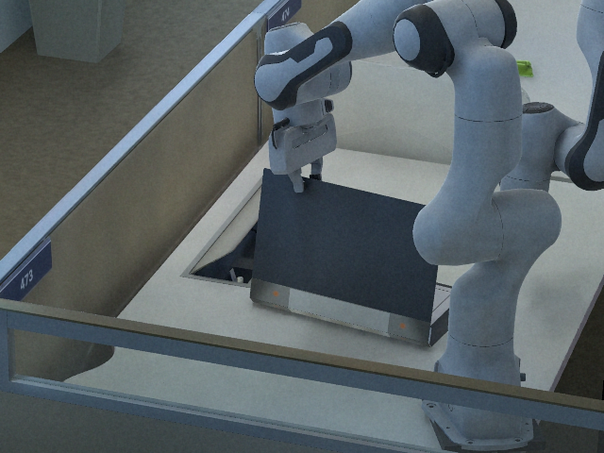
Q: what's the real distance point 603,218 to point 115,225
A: I'd say 1.04 m.
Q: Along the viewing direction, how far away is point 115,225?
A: Close to 4.47 m.
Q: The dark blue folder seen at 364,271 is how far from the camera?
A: The dark blue folder seen at 364,271 sits about 4.39 m away.
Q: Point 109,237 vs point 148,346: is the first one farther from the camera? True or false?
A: true
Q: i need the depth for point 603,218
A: Roughly 4.91 m from the viewpoint.
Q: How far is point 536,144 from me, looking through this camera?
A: Point 536,144 sits about 4.40 m away.
